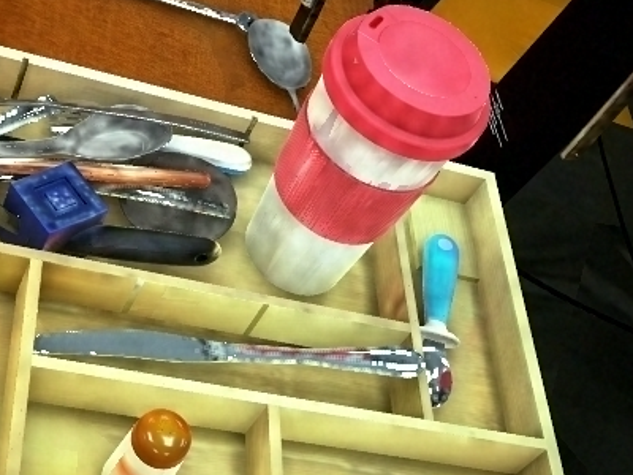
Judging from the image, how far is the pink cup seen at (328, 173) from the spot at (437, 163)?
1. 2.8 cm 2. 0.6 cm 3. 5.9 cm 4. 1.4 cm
3

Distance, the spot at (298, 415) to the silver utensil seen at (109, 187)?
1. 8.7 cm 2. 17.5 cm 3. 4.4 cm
2

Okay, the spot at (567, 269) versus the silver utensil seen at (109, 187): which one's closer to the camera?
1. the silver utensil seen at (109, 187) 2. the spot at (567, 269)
1

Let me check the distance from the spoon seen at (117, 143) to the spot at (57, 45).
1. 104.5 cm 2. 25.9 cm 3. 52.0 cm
2

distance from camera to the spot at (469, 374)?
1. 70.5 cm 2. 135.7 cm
1

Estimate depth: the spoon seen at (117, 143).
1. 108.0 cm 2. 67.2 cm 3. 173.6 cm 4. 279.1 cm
2

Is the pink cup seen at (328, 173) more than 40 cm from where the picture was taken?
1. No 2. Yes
2

